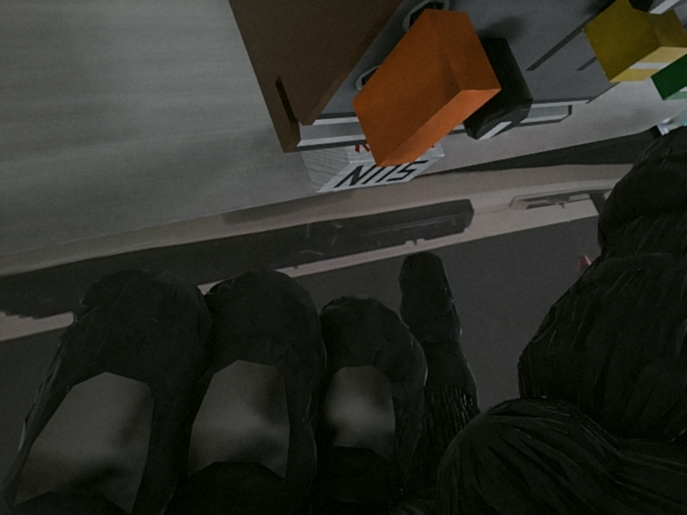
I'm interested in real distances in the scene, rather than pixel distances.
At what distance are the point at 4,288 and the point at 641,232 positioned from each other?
49.5cm

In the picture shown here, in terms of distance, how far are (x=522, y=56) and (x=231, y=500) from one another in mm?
187

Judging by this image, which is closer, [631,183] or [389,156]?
[631,183]

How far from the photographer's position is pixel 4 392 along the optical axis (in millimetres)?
394

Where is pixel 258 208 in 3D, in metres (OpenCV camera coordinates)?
(-0.098, -0.057, 0.538)

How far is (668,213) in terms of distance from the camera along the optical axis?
67 mm

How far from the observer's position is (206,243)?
1.644 feet

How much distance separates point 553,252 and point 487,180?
152 millimetres

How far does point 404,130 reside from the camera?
13.7cm

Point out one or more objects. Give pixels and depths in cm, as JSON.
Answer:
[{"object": "orange connector", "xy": [431, 103], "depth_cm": 12.6}]

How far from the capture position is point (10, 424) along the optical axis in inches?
15.34

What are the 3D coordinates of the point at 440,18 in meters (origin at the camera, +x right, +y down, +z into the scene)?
(0.026, -0.063, 0.122)

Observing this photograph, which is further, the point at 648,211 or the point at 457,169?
the point at 457,169

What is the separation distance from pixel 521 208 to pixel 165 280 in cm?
72.1

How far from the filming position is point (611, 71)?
15.7 cm

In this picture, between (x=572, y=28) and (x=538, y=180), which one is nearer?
(x=572, y=28)

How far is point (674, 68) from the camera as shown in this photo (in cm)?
20.5

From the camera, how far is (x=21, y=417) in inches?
15.51
